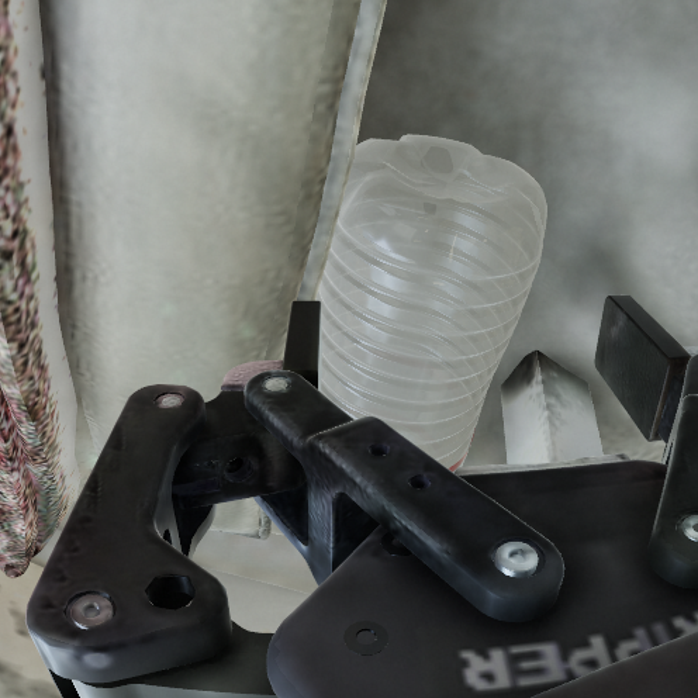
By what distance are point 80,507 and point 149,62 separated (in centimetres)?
7.7

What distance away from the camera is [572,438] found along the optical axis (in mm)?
237

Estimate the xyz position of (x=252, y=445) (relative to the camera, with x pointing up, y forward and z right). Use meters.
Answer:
(-0.017, 0.115, -0.017)

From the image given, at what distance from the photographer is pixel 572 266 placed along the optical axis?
0.23m

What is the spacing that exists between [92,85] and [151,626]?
9.3 cm

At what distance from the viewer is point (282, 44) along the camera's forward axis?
11.0 cm

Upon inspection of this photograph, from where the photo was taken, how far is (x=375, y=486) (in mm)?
87

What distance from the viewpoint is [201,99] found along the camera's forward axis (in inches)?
4.44

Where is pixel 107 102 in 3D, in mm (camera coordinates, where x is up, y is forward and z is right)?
(45, 110, -46)

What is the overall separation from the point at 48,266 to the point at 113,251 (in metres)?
0.01

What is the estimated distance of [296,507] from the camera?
12.1 cm

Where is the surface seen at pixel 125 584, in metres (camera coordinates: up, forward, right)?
(-0.030, 0.074, -0.026)

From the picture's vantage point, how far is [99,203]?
126 mm

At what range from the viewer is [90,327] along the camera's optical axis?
15.5 centimetres

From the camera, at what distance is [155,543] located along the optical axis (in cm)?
8.1

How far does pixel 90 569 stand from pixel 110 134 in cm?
8.1
